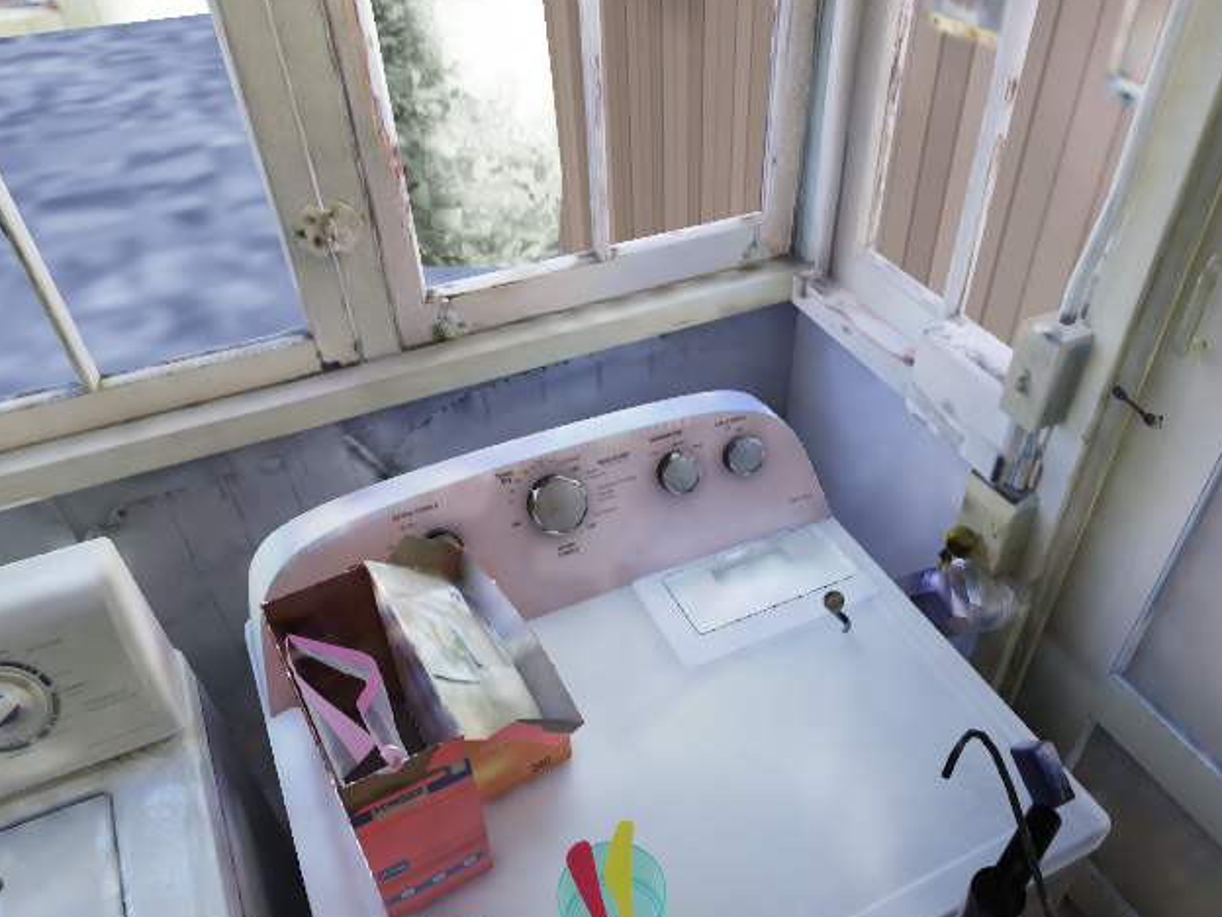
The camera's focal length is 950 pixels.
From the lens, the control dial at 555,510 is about 1084 millimetres away.
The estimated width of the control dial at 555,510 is 70 millimetres.
